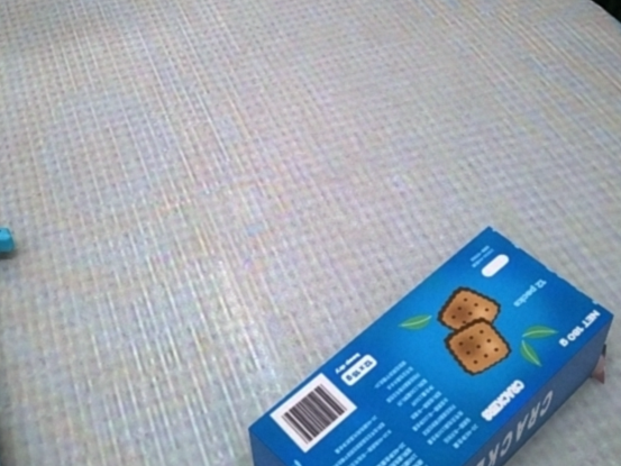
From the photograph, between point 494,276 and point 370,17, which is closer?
point 494,276

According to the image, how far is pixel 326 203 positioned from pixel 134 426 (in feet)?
0.747

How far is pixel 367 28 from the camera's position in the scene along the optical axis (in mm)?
839

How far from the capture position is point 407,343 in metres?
0.508

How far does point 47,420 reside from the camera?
1.786ft

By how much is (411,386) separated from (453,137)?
294 mm

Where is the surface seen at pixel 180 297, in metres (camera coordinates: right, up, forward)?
(-0.091, -0.045, 0.611)

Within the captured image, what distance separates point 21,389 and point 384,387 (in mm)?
238

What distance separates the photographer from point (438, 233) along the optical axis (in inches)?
25.47

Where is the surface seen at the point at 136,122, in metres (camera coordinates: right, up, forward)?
(-0.149, 0.094, 0.748)

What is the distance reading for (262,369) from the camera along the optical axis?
56.6 cm

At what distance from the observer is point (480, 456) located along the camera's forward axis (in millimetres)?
467

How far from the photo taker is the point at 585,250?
630mm

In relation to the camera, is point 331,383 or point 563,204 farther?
point 563,204

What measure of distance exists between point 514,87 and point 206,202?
295 millimetres

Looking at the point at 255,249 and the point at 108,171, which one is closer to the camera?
the point at 255,249

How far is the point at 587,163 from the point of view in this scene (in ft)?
2.283
